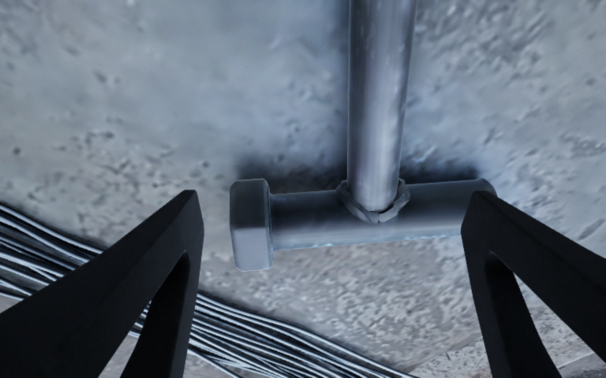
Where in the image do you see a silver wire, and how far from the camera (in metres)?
(295, 362), 0.339 metres

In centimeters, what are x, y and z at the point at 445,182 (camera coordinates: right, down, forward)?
(7.7, -0.4, 22.9)

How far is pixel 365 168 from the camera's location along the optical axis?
196mm

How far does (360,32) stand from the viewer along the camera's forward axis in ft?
0.524

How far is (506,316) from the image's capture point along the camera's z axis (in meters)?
0.090

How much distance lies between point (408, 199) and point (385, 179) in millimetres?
22

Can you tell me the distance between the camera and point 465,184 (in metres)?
0.224

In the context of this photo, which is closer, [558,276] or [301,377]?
[558,276]

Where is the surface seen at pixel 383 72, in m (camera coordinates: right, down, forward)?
(0.031, -0.045, 0.166)

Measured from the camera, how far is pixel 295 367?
35.6cm

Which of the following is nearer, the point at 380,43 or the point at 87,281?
the point at 87,281

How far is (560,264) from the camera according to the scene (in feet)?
0.224

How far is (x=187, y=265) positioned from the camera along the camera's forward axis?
0.095m

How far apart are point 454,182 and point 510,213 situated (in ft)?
0.484

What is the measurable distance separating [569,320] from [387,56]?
0.119 m

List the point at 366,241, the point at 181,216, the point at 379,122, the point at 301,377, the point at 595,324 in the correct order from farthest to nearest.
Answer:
the point at 301,377 → the point at 366,241 → the point at 379,122 → the point at 181,216 → the point at 595,324

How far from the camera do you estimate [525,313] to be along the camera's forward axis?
3.54 inches
